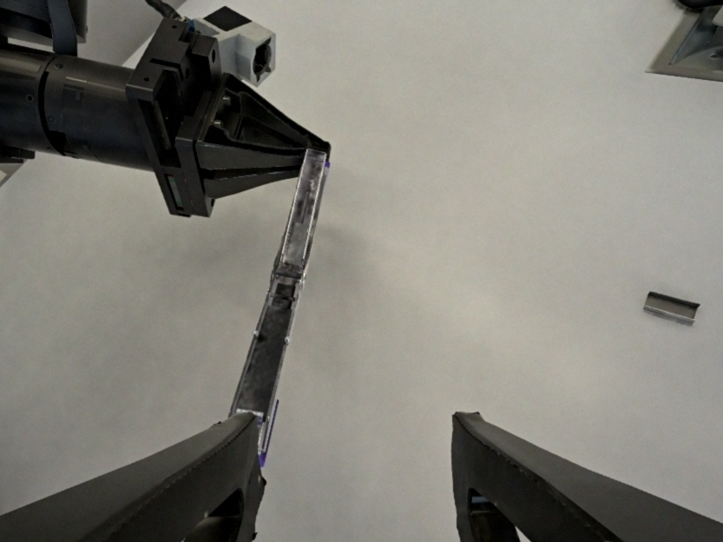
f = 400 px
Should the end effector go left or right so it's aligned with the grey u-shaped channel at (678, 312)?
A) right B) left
A) right
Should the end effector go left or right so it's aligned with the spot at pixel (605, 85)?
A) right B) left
A) right
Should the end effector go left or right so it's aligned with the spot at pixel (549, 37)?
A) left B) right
B) right
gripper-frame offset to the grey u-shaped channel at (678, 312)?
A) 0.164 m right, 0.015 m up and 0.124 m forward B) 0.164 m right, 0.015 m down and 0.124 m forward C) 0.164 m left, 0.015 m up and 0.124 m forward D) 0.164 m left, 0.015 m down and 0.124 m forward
B) 0.164 m right, 0.015 m down and 0.124 m forward
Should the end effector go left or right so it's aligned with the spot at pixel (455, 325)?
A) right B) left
A) right
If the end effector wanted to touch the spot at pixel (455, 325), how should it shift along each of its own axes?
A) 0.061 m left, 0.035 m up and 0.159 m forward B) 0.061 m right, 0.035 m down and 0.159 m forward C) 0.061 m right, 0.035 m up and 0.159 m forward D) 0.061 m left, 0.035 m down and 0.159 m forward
B) 0.061 m right, 0.035 m down and 0.159 m forward
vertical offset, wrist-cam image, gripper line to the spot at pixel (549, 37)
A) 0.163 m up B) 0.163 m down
A) 0.163 m up
